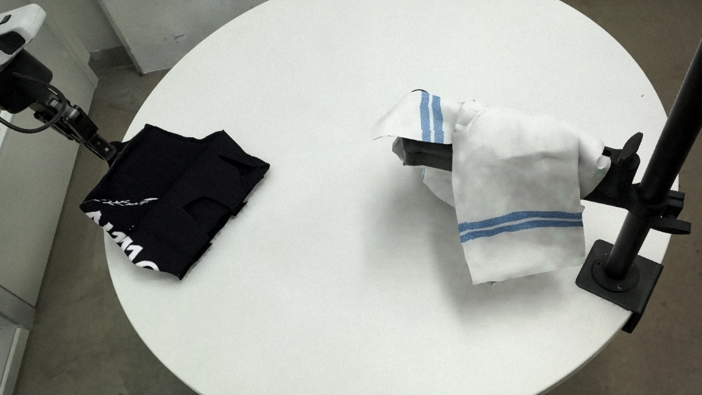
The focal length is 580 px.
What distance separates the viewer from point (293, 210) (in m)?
0.893

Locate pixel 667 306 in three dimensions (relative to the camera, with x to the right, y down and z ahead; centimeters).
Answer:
(76.7, 26.5, 141.1)

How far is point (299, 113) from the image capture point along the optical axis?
1.003 meters

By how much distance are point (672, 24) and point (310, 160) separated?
1571 millimetres

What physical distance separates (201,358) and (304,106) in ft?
1.487

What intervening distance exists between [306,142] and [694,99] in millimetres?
610

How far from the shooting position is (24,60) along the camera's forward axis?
0.710 metres

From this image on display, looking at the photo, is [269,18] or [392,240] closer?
[392,240]

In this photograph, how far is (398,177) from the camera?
0.894m

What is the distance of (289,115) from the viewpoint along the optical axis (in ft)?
3.295

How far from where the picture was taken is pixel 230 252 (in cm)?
87.1

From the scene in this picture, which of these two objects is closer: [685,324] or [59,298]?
[685,324]

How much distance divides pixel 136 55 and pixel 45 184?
0.602 meters

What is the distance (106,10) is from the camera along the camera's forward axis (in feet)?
6.559

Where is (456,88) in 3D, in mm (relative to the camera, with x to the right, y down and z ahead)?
(177, -183, 974)

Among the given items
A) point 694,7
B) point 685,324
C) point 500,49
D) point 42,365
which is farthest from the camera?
point 694,7

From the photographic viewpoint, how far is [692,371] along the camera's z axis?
1322mm
